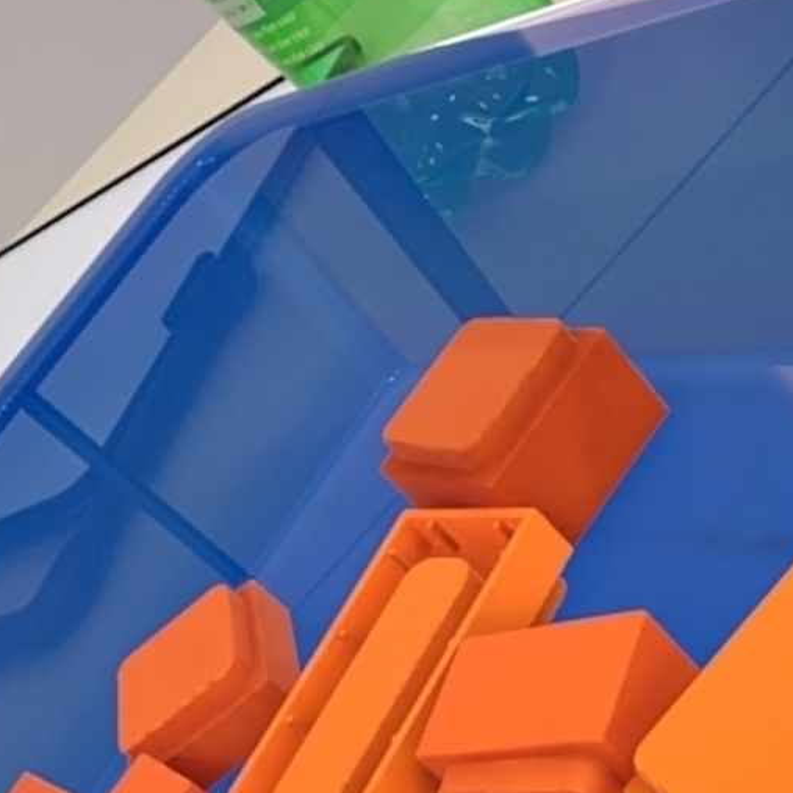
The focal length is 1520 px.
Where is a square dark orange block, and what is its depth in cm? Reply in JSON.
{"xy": [529, 443], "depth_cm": 22.5}
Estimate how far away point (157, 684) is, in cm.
26.1
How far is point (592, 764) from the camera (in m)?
0.181
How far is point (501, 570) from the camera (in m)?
0.215
